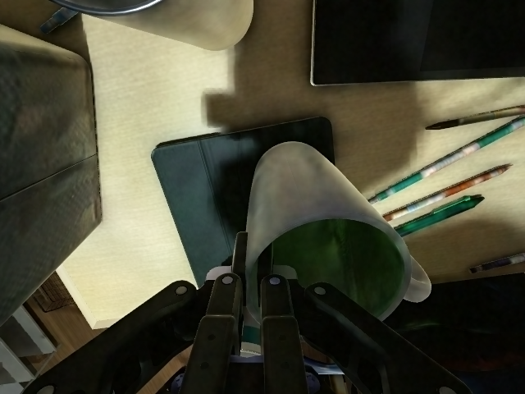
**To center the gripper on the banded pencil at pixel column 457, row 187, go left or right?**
Right.

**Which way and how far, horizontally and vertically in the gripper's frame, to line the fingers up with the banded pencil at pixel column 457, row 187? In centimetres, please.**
Right 22.3 cm, then down 2.3 cm.

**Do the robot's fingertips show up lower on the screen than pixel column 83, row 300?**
Nope.

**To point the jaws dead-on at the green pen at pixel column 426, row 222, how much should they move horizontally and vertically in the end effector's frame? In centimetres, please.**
Right 19.7 cm, then down 6.5 cm.

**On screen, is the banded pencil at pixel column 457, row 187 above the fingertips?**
Yep.

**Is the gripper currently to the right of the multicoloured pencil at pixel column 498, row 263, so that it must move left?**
Nope.

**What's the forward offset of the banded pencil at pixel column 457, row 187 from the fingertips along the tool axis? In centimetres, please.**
14.4 cm.

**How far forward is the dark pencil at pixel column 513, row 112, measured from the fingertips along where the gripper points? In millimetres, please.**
144 mm.

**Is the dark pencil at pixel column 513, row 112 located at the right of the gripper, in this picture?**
Yep.

